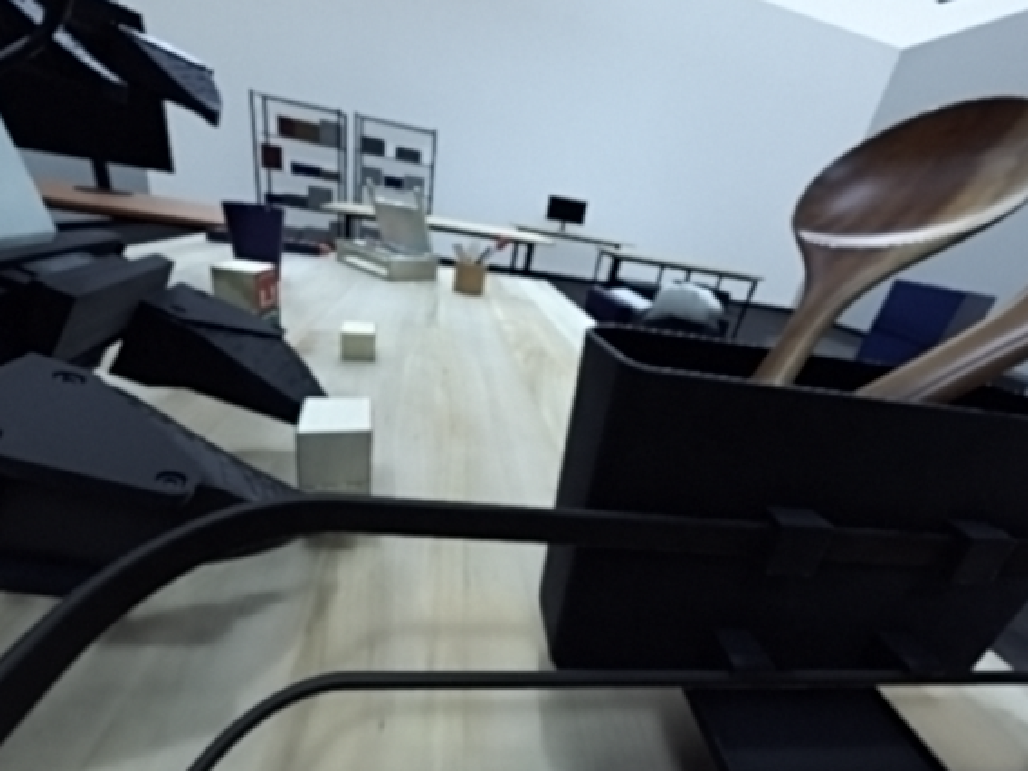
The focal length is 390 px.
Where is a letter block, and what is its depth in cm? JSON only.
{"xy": [341, 431], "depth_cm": 16.9}
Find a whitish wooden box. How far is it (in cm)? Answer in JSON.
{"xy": [357, 254], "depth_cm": 80.3}
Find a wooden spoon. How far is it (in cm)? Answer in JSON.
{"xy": [1001, 152], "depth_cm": 13.3}
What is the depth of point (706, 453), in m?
0.089
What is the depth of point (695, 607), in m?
0.106
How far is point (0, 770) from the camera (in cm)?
10.4
